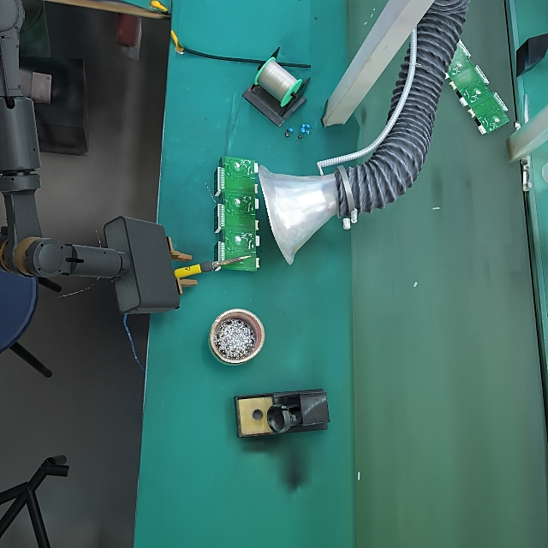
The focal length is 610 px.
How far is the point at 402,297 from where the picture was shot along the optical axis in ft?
3.733

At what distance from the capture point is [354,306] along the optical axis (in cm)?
111.4

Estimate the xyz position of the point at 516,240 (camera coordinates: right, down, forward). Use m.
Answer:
(0.487, -0.068, 1.219)

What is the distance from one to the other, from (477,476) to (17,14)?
101.2cm

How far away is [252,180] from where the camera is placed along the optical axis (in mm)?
1103

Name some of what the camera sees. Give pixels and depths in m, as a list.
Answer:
- light grey post (378, 43): 0.935 m
- brown round container (239, 312): 1.002 m
- black soldering iron stand (284, 411): 0.948 m
- solder wire spool (288, 84): 1.094 m
- green circuit board (239, 208): 1.080 m
- fume extractor hose (402, 139): 0.974 m

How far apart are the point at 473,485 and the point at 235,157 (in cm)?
72.1

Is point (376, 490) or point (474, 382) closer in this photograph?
point (376, 490)

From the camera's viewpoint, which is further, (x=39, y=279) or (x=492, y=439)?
(x=39, y=279)

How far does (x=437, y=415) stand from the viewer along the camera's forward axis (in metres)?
1.092

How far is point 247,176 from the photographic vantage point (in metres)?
1.102

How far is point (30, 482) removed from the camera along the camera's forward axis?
139.8 cm

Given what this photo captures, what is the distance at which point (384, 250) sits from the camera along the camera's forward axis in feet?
3.790

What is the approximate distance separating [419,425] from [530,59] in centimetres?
79.3

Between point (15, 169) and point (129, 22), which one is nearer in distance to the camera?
point (15, 169)

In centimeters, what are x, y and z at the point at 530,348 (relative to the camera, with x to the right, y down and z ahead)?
(49.1, 14.2, 116.3)

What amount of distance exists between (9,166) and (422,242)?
0.749m

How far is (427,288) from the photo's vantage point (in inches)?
45.39
